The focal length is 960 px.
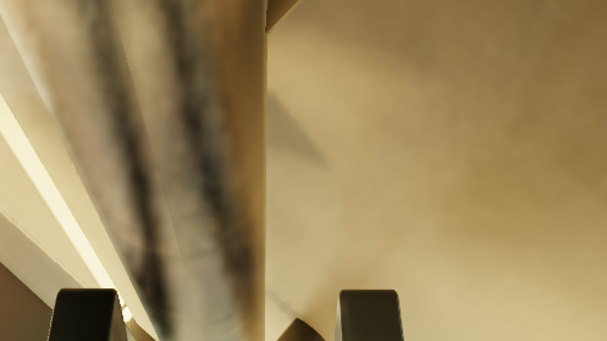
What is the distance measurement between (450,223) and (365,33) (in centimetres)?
2.9

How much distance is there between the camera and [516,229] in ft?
0.308

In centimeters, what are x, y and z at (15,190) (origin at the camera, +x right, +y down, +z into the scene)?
(-11.9, 0.8, 39.6)

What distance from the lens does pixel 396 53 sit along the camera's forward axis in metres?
0.083

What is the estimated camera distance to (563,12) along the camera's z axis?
0.208ft

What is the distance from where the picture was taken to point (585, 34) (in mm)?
64

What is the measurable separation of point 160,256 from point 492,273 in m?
0.054

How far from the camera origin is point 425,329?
142 mm

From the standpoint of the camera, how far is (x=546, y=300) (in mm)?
102

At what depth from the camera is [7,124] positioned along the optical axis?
0.954 ft

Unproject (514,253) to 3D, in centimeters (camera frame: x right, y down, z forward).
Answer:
(2.1, 0.8, 9.9)

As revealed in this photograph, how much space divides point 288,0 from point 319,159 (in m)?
0.072

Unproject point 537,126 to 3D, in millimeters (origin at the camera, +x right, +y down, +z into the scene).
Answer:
(19, -4, 77)

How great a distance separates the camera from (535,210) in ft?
0.289

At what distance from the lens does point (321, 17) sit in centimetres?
8.8

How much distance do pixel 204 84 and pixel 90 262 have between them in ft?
1.323

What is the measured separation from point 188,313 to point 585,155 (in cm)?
3.4

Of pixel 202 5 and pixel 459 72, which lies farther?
pixel 459 72

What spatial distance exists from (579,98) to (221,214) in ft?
0.094
